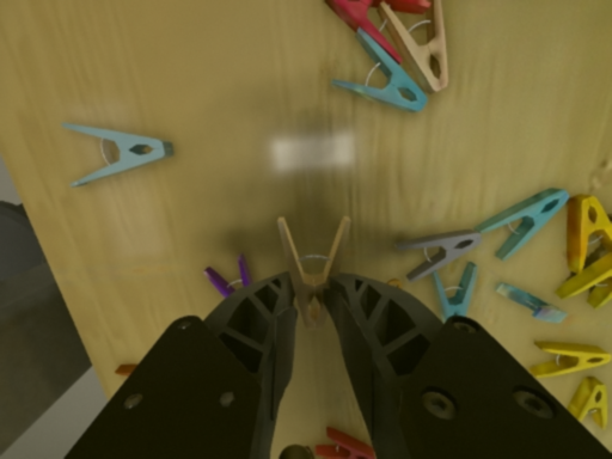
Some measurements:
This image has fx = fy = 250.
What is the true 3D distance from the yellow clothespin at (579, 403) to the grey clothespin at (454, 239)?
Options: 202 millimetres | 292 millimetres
202 millimetres
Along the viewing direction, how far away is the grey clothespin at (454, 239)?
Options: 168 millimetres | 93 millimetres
168 millimetres
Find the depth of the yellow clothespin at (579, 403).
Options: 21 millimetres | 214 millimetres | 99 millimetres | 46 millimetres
214 millimetres
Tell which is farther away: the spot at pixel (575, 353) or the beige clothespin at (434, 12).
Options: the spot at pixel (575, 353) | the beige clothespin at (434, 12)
the spot at pixel (575, 353)
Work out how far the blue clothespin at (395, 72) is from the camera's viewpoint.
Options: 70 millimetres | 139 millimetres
139 millimetres
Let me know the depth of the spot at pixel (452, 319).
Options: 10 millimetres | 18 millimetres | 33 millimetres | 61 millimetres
61 millimetres
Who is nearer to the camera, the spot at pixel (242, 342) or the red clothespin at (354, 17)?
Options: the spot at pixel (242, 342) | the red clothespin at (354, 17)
the spot at pixel (242, 342)
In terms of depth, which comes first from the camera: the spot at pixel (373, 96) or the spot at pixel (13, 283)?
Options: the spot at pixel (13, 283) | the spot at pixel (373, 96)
the spot at pixel (373, 96)
